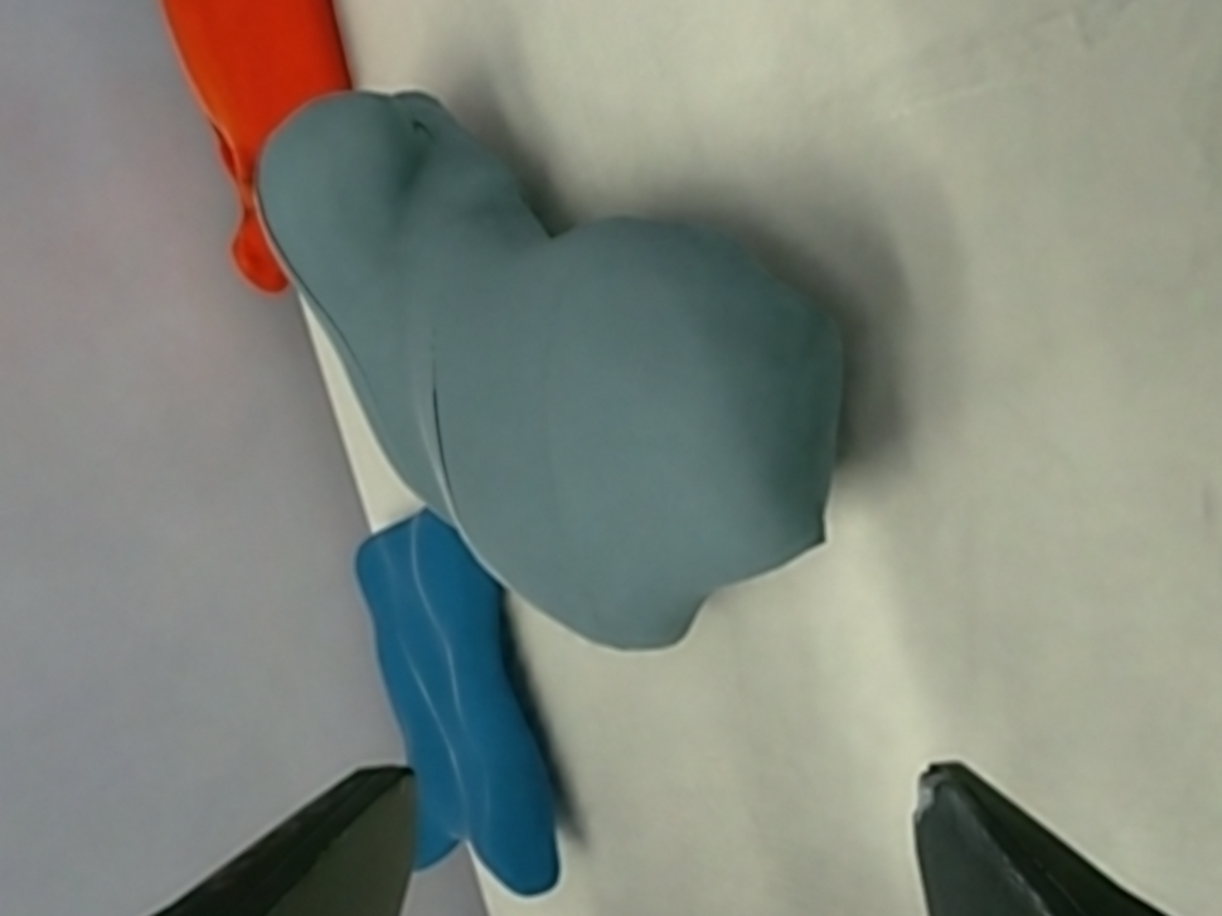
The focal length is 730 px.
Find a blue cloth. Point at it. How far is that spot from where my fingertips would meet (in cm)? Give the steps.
Where the fingertips would meet: pixel (669, 877), depth ≈ 8.7 cm
Blue cloth: pixel (439, 681), depth ≈ 51.6 cm
Ahead = object depth - fingertip depth = 51.6 - 8.7 = 42.9 cm
Right of the fingertips ≈ -17.0 cm
Down from the fingertips ≈ 8.2 cm
Total distance = sqrt(ahead^2 + right^2 + down^2) = sqrt(42.9^2 + (-17.0)^2 + 8.2^2) = 46.9 cm
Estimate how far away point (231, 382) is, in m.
0.664
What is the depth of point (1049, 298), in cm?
17.6
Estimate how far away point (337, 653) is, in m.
0.684
